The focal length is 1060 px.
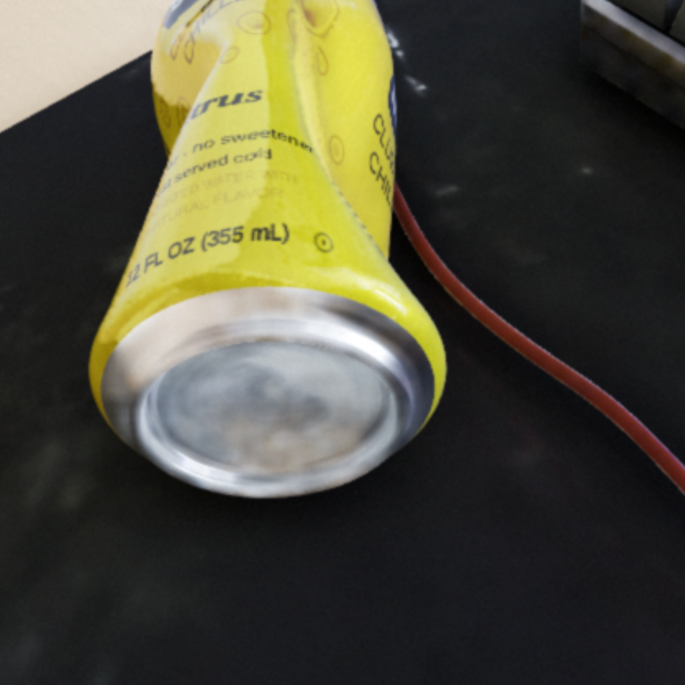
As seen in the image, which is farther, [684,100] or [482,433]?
[684,100]

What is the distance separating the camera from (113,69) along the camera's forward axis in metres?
0.320

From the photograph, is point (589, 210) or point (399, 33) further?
point (399, 33)

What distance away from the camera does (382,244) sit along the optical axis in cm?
24.4

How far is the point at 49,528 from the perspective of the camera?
0.749 ft

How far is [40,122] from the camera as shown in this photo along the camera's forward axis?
0.994ft

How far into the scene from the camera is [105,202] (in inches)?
11.13

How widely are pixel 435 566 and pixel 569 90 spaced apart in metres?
0.148

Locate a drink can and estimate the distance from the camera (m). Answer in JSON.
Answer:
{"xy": [295, 331], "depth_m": 0.173}

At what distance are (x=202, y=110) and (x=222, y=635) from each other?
0.102m

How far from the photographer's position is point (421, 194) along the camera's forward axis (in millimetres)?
277

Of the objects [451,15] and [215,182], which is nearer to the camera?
[215,182]

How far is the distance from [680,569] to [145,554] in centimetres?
10.9

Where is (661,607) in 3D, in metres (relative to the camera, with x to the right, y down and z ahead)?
(0.062, 0.051, 0.209)

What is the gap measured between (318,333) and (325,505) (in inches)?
2.51

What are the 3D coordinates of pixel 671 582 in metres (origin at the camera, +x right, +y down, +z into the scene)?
(0.065, 0.047, 0.212)

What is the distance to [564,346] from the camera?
246 mm

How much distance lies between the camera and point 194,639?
212mm
